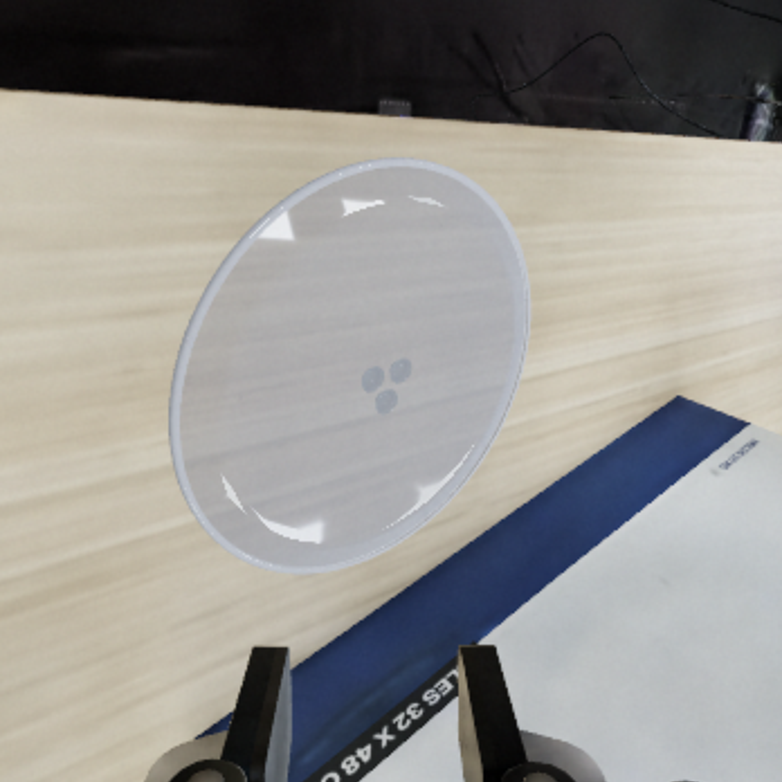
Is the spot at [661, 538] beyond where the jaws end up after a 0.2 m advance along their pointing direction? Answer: Yes
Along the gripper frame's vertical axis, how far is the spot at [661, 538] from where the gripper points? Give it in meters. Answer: 0.098 down
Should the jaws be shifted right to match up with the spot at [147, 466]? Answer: No
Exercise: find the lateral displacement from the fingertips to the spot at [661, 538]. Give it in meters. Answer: 0.198 to the right
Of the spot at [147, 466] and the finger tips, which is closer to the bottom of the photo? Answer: The finger tips
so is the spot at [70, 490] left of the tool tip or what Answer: Yes
